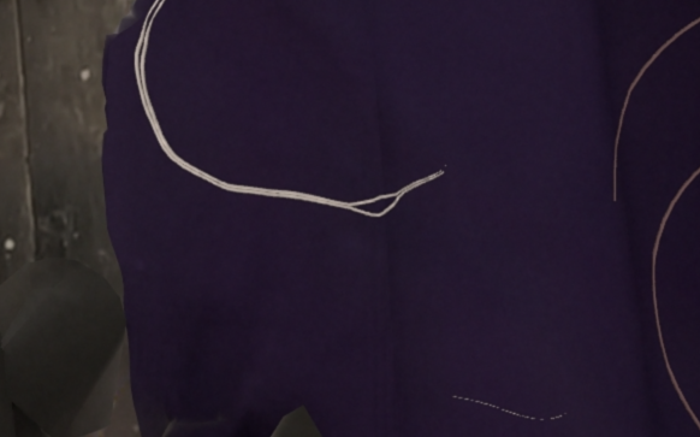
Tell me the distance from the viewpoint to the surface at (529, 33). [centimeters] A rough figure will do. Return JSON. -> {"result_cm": 15}
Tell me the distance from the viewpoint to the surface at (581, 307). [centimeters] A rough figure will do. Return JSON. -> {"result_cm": 14}
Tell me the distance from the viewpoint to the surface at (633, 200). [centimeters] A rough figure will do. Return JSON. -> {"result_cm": 15}
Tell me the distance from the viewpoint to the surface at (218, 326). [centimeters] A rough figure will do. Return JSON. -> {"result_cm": 11}
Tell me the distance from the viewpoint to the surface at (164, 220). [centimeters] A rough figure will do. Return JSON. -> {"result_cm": 11}
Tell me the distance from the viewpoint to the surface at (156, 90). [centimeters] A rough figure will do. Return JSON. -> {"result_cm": 11}
